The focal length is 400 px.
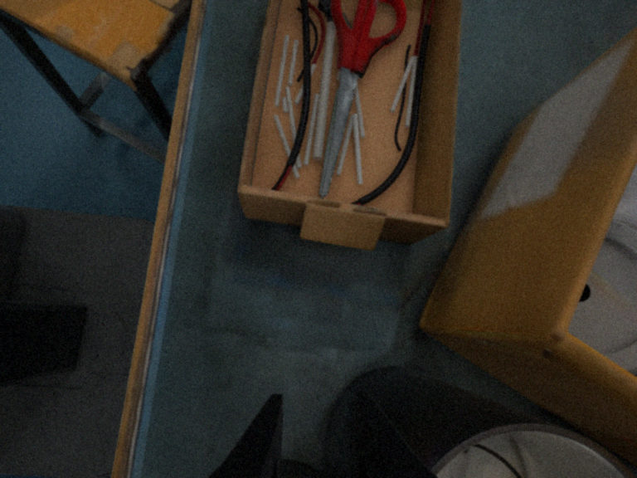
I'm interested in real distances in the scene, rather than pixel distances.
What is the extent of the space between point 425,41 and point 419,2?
4.8cm

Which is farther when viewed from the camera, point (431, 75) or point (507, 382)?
point (431, 75)

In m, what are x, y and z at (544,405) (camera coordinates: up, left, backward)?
(-0.113, -0.153, -0.270)

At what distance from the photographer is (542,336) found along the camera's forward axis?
149 millimetres

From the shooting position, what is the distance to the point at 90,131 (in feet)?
3.617

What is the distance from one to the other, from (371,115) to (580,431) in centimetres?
27.3

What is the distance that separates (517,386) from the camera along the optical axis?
0.266 metres

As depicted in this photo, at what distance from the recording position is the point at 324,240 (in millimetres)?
251

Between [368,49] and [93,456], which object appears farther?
[93,456]

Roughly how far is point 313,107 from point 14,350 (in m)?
0.591

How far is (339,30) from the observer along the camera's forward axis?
30.8 centimetres

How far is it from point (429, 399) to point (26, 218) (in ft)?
3.004

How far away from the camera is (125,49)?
0.577 metres

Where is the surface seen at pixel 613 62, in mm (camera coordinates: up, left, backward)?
(98, -163, -221)

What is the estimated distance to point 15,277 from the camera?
2.600 feet

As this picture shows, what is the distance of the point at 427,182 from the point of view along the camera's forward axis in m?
0.280
